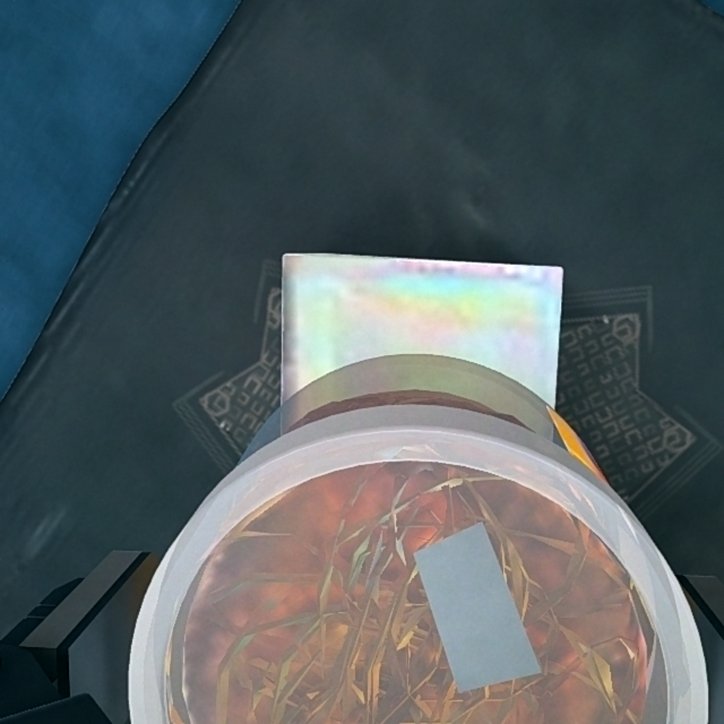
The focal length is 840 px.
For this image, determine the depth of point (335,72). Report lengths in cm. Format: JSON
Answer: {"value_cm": 22.9}
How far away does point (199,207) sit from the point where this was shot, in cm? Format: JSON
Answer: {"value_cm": 23.7}
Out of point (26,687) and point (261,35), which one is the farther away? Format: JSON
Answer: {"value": "point (261,35)"}
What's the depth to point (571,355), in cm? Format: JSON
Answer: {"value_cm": 23.6}
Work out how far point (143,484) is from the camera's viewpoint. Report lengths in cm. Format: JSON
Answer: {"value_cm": 25.0}
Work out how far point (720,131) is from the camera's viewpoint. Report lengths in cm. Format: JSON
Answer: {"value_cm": 22.5}
